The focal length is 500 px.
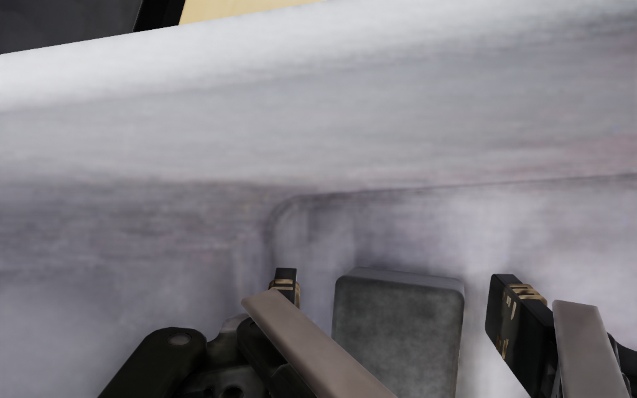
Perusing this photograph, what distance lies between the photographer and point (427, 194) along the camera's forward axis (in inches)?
7.23

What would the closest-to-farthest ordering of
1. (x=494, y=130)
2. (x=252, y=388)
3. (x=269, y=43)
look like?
(x=269, y=43), (x=494, y=130), (x=252, y=388)

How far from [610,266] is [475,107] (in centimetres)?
14.6

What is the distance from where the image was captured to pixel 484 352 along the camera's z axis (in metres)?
0.18

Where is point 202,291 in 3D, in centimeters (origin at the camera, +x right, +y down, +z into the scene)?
(-3.6, 2.9, 15.4)

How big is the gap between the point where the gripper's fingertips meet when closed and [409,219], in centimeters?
3.0

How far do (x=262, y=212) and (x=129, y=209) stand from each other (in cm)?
7.6

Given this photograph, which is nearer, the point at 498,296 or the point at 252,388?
the point at 252,388

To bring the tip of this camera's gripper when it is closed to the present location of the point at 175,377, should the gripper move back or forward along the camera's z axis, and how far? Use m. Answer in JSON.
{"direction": "back", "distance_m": 0.071}

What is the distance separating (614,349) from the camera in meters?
0.11

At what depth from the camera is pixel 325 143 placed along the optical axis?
2.82 inches

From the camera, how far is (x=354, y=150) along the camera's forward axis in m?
0.08

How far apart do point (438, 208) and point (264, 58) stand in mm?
154

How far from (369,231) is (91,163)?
0.406 ft

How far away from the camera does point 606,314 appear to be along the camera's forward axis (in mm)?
169

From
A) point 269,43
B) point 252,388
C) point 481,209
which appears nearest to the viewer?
point 269,43

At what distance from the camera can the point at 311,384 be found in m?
0.09

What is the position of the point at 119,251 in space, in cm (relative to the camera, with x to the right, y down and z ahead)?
(-4.8, 1.3, 11.9)

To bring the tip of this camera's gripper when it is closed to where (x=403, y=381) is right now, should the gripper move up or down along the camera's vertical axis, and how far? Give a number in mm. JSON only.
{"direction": "down", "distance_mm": 27}

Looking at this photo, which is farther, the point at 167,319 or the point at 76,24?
the point at 76,24

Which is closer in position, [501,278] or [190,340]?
[190,340]

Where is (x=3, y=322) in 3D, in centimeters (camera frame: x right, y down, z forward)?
(-5.8, 2.3, 9.1)

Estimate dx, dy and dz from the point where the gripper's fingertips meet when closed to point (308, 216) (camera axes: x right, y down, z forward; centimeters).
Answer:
(-2.9, -2.5, 2.6)

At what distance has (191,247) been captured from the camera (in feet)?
0.49

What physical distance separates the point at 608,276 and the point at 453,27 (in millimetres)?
166

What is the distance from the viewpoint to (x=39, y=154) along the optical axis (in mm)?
72
